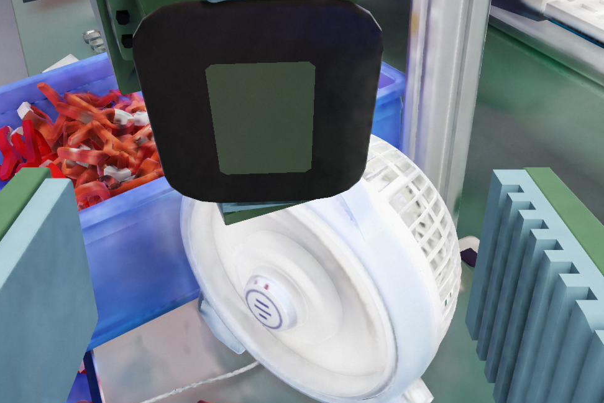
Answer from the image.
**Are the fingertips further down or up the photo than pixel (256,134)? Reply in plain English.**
The fingertips are further down in the photo.

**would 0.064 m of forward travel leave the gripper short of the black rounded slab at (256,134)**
No.

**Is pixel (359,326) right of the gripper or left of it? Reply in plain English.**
In this image, pixel (359,326) sits on the gripper's right.

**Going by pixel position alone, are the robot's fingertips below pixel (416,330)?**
No.

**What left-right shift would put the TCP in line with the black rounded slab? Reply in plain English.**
In the left-right direction, the black rounded slab is displaced from the claw by 0.005 m left.

